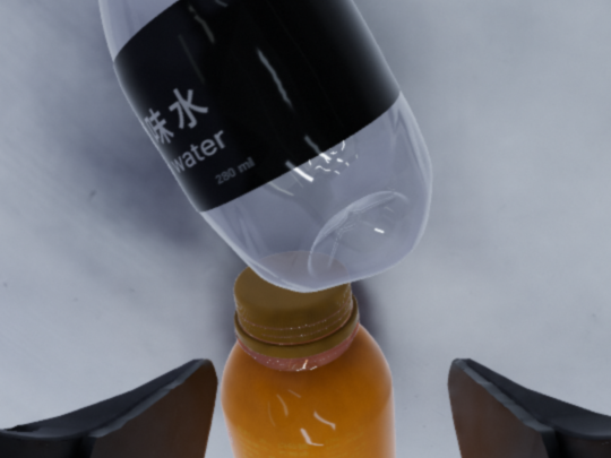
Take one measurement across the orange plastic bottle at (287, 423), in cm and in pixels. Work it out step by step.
Physical size ≈ 5.9 cm
Edge pixels: (227, 432), (394, 409)
Size in pixels = √((394 - 227)² + (432 - 409)²) = 169 px
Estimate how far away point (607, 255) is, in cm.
19.6
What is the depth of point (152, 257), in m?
0.189
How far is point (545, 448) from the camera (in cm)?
7.5
